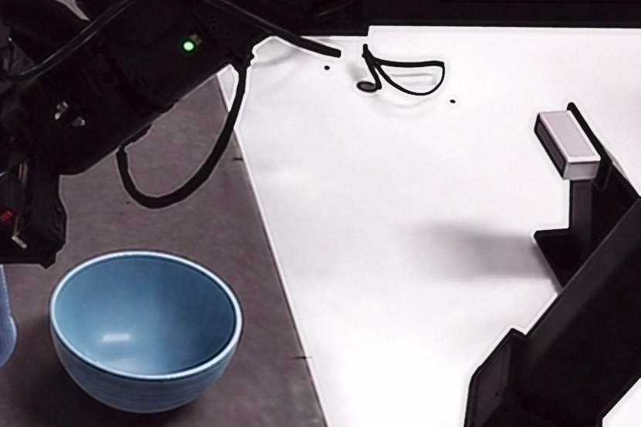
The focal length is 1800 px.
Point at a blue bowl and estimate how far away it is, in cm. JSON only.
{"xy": [109, 348], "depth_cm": 116.7}
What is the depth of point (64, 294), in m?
1.137
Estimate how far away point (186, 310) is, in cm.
116.9
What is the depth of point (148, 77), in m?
0.868
